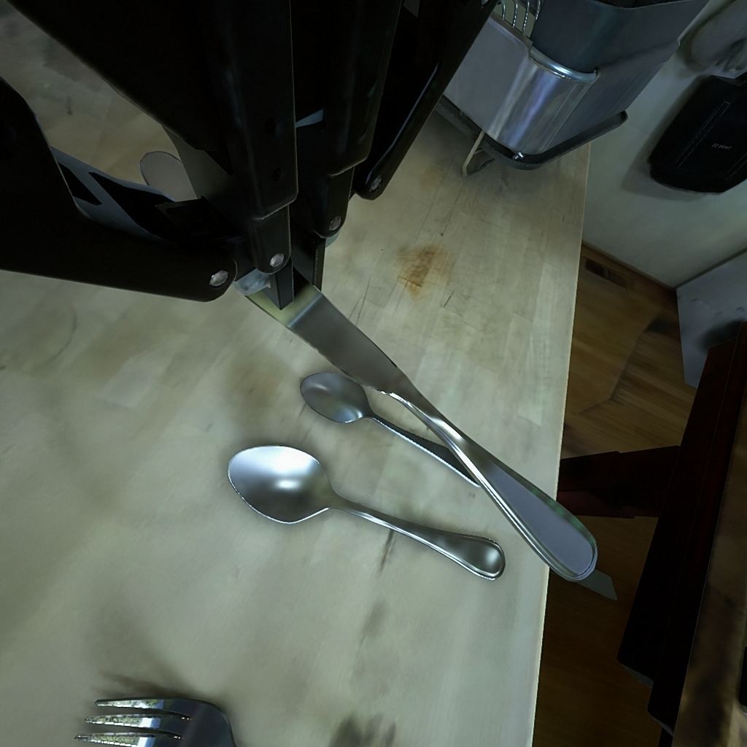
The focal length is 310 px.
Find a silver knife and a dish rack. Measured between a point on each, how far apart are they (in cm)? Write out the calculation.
Silver knife: at (515, 502), depth ≈ 12.6 cm
Dish rack: at (521, 115), depth ≈ 28.1 cm
Gap in the image plane ≈ 30.0 cm
Depth gap = 28.1 - 12.6 = 15.5 cm
Straight-line distance = sqrt(gap in the image plane^2 + depth gap^2) = sqrt(30.0^2 + 15.5^2) = 33.8 cm
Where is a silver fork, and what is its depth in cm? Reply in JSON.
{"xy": [210, 731], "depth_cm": 14.8}
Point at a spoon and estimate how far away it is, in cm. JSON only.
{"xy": [338, 397], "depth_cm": 21.4}
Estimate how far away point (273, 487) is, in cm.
18.6
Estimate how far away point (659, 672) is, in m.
0.269
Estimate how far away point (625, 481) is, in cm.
45.7
